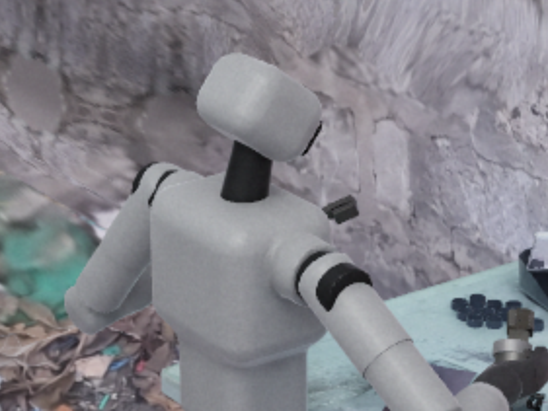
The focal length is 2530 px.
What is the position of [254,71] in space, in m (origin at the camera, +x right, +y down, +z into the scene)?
(-0.029, -0.198, 3.730)

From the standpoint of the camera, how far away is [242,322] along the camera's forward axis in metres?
3.75

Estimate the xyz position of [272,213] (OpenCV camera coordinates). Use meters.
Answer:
(-0.003, 0.012, 3.767)

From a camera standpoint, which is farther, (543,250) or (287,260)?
(543,250)

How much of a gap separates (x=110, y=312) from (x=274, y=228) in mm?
557

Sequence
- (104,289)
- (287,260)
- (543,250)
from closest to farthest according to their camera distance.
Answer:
(287,260) < (104,289) < (543,250)

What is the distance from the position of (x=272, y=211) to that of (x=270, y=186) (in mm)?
72

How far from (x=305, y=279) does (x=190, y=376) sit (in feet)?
1.17

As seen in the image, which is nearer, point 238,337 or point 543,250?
point 238,337

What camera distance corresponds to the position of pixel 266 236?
146.84 inches

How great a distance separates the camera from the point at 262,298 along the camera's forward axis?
375.0 centimetres

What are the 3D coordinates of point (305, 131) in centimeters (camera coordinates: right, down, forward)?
(4.6, -11.0, 377.2)

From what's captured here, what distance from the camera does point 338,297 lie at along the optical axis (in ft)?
11.93

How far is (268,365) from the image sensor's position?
3846 mm

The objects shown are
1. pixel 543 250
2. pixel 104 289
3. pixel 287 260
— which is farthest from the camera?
pixel 543 250

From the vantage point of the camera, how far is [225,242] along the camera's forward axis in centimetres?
372.0

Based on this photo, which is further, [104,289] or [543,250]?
[543,250]

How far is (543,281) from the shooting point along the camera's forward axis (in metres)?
4.52

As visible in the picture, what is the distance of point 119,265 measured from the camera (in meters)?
4.10

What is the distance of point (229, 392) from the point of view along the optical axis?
151.57 inches

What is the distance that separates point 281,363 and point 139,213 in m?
0.36

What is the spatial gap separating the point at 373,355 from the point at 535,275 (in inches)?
38.71

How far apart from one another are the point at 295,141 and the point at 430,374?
0.42 meters
